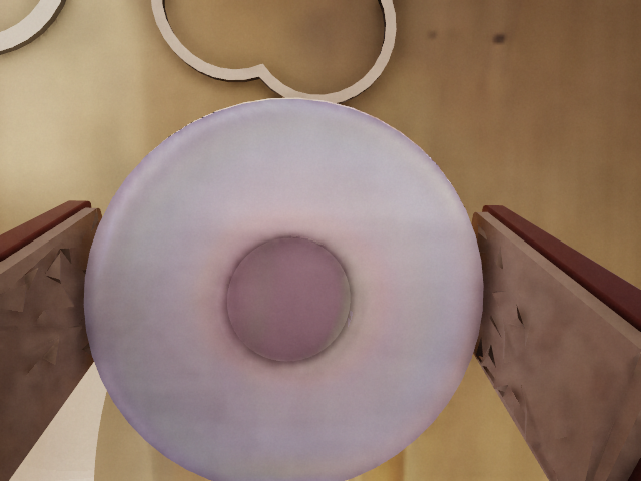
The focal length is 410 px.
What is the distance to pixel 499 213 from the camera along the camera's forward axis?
0.217 feet

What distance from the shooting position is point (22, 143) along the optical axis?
12.6 centimetres

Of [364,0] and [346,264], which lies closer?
[346,264]

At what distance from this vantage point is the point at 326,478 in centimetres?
6.5

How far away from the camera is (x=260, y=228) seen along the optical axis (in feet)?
0.198

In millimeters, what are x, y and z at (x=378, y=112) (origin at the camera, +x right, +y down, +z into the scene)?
(18, -40, 130)

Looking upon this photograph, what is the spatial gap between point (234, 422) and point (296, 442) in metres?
0.010

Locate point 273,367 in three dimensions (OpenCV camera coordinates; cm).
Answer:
(-0.7, 2.0, 6.4)

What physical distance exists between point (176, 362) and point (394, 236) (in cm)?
3.8

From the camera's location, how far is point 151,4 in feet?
0.409

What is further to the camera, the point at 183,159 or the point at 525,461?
the point at 525,461

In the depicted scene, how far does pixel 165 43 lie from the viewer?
12.6cm

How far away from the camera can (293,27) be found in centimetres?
12.7

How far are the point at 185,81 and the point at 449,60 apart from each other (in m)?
0.083

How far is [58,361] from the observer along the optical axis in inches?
2.18

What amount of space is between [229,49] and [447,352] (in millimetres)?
110

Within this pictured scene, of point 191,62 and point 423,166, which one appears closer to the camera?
point 423,166

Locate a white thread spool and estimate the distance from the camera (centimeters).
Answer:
(314, 318), 6.4 centimeters
